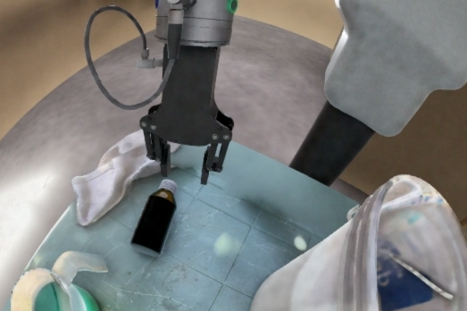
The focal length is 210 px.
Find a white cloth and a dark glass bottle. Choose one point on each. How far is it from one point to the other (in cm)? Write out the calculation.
White cloth: at (116, 183), depth: about 33.0 cm
Dark glass bottle: at (159, 223), depth: about 28.6 cm
Gap across the image: about 10.8 cm
Depth gap = 33.0 - 28.6 = 4.4 cm
Total distance = sqrt(gap across the image^2 + depth gap^2) = sqrt(10.8^2 + 4.4^2) = 11.7 cm
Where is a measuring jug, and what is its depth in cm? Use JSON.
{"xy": [52, 293], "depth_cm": 19.6}
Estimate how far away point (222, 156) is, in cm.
20.9
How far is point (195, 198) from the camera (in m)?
0.370
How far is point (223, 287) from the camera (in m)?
0.294
